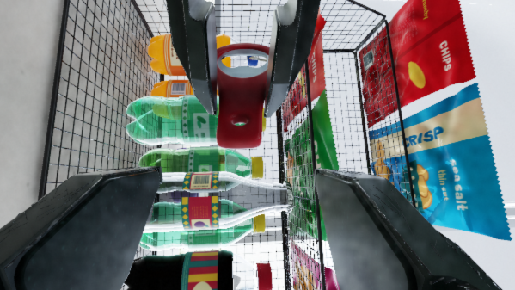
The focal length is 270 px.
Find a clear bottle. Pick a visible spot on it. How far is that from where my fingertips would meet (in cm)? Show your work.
Where the fingertips would meet: pixel (236, 177), depth ≈ 8.8 cm
Clear bottle: pixel (194, 190), depth ≈ 22.7 cm
Ahead = object depth - fingertip depth = 22.7 - 8.8 = 13.9 cm
Right of the fingertips ≈ -4.6 cm
Down from the fingertips ≈ 3.7 cm
Straight-line distance = √(ahead² + right² + down²) = √(13.9² + (-4.6)² + 3.7²) = 15.1 cm
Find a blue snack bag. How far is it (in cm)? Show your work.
Location: (436, 132)
Edge pixels: (438, 102), (466, 231)
Size in pixels = √((466 - 438)² + (231 - 102)²) = 132 px
Physical size ≈ 14.1 cm
Distance = focal length · physical size / size in pixels = 270 · 14.1 / 132 = 28.8 cm
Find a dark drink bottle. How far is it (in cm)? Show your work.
Location: (197, 271)
Edge pixels: (127, 288), (257, 280)
Size in pixels = √((257 - 127)² + (288 - 280)²) = 130 px
Physical size ≈ 13.7 cm
Distance = focal length · physical size / size in pixels = 270 · 13.7 / 130 = 28.5 cm
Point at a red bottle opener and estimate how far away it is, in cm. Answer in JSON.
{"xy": [237, 84], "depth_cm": 14.3}
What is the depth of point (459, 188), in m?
0.28
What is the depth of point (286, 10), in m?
0.12
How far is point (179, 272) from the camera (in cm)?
28.3
